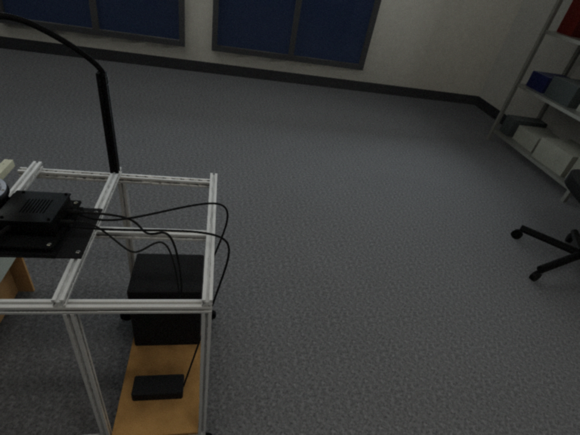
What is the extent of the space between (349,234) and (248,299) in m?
0.716

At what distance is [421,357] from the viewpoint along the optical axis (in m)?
1.448

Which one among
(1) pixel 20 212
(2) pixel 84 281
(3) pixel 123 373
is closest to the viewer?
(1) pixel 20 212

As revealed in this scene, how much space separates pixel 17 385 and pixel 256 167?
5.358ft

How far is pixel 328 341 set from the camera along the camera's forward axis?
1439 mm

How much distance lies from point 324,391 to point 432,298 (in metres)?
0.730

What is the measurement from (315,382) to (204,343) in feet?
2.119

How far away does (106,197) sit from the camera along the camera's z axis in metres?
0.896

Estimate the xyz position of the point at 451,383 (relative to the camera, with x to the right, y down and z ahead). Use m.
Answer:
(0.595, 0.612, 1.378)

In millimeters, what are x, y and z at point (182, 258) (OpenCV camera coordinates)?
(-340, 130, 1181)

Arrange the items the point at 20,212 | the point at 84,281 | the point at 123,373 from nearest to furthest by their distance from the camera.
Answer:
the point at 20,212 < the point at 123,373 < the point at 84,281

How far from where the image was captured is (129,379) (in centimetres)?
111.4

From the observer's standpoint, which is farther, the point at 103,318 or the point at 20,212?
the point at 103,318

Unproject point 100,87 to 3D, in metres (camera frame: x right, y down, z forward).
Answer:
(-0.430, -0.295, 0.847)

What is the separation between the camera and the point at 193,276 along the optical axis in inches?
44.42

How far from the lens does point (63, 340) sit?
127.1 centimetres

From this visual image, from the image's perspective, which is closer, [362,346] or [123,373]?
[123,373]

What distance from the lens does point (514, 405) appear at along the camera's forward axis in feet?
4.414

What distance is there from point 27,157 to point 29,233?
171.9 centimetres

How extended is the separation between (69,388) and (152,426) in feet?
1.084

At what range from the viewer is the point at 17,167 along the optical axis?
2004 millimetres

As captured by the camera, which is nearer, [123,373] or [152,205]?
[123,373]

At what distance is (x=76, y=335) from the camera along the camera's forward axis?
715 mm
